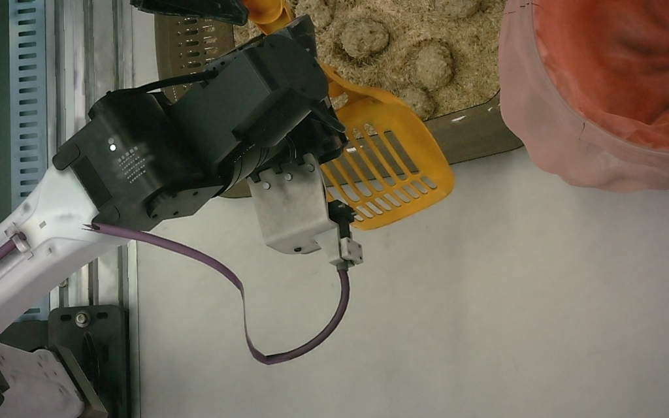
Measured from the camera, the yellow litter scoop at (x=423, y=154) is 4.9 feet away.
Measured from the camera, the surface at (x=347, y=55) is 5.7 feet away.
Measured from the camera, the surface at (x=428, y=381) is 5.6 feet away.
